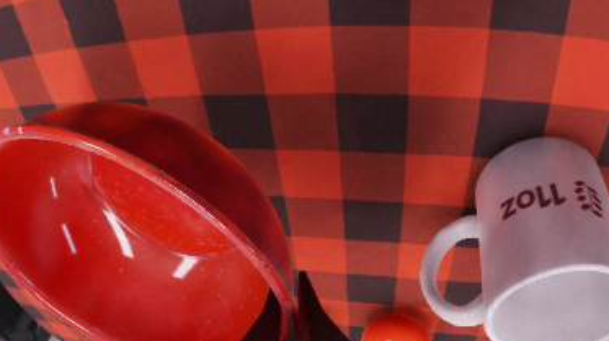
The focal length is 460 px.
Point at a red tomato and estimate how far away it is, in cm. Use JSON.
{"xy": [391, 338], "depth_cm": 35.0}
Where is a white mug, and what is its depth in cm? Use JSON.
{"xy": [528, 270], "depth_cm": 17.9}
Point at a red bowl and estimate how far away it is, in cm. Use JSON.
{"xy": [162, 219], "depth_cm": 23.2}
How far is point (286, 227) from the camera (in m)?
0.34
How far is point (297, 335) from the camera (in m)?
0.16
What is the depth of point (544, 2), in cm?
17.8
